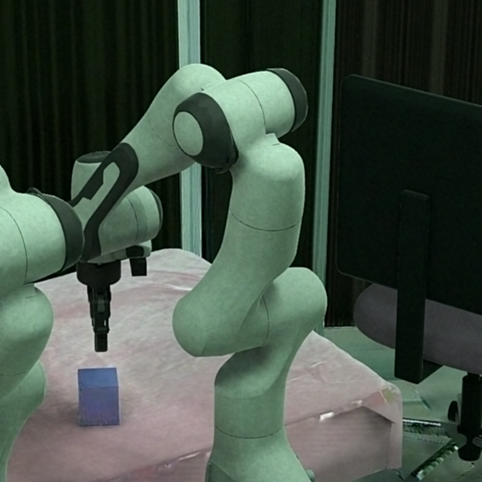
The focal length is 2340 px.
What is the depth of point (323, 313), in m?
3.626
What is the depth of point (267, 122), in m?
3.442
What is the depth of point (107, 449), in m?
3.930
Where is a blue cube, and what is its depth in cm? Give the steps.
Position in the image: (96, 413)
Opposite edges: (98, 367), (99, 426)
Size in pixels = sqrt((99 - 98)**2 + (426 - 367)**2) = 59 px
Real size ~ 10.2 cm
Distance from the camera = focal length * real size / size in pixels = 2340 * 10.2 / 59 = 404.5 cm
